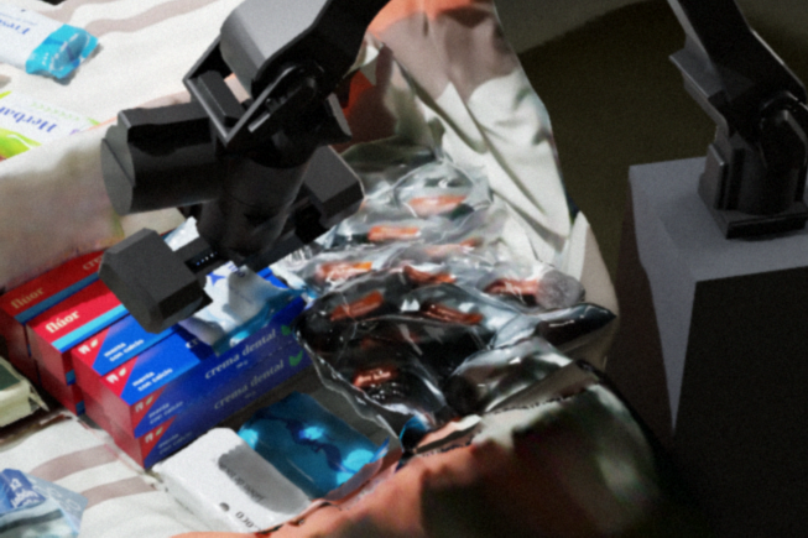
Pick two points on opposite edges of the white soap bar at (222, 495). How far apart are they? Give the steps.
Real size: about 5.8 cm
Opposite edges: (201, 520), (259, 455)
Size in the image = sqrt((259 - 201)^2 + (520 - 455)^2) = 87 px
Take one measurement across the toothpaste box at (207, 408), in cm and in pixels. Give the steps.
Real size: about 15.0 cm
Opposite edges: (120, 447), (309, 365)
Size in the image = sqrt((309 - 120)^2 + (447 - 365)^2) = 206 px
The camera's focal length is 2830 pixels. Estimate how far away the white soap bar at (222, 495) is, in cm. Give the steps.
Distance = focal length * real size / size in the image = 2830 * 5.8 / 87 = 188.7 cm
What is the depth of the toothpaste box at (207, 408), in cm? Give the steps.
Distance = focal length * real size / size in the image = 2830 * 15.0 / 206 = 206.1 cm
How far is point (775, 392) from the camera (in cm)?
206.9
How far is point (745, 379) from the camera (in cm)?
205.0
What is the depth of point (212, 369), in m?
1.94
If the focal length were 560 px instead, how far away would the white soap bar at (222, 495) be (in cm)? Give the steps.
Distance = focal length * real size / size in the image = 560 * 5.8 / 87 = 37.3 cm
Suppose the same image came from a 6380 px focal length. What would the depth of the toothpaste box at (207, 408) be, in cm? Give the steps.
Distance = focal length * real size / size in the image = 6380 * 15.0 / 206 = 464.6 cm
